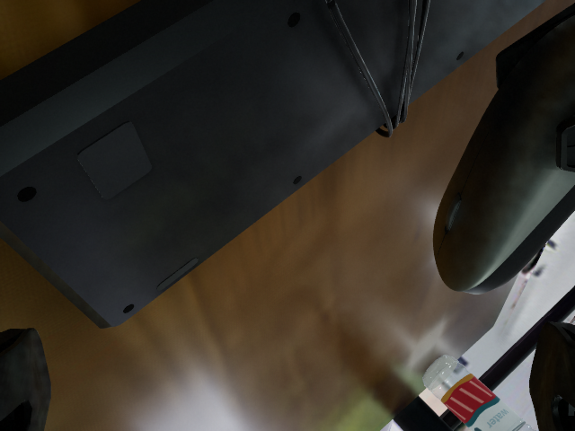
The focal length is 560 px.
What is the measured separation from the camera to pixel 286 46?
7.23 inches

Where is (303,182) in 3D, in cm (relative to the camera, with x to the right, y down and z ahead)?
(0.8, -1.6, 27.1)

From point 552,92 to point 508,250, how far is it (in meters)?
0.050

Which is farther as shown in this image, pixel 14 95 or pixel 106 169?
pixel 106 169

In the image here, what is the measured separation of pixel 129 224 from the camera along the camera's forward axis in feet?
0.634

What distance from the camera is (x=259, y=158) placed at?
224 mm

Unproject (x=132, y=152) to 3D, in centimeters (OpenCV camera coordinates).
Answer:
(-4.6, -1.9, 16.7)

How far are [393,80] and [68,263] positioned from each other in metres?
0.162

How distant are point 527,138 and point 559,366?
0.348 feet

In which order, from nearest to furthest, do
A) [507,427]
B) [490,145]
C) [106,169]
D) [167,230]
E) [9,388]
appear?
1. [9,388]
2. [106,169]
3. [490,145]
4. [167,230]
5. [507,427]

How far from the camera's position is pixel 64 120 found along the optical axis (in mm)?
145

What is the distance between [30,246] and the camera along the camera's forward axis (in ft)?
0.544

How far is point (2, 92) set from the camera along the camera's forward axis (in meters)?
0.143

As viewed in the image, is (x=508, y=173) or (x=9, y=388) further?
(x=508, y=173)

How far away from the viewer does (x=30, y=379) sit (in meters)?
0.083

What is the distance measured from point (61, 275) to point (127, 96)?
0.071m

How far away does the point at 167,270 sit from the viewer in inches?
9.33

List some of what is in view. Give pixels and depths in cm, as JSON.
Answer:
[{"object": "clear plastic water bottle", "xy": [482, 415], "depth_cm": 79.2}]
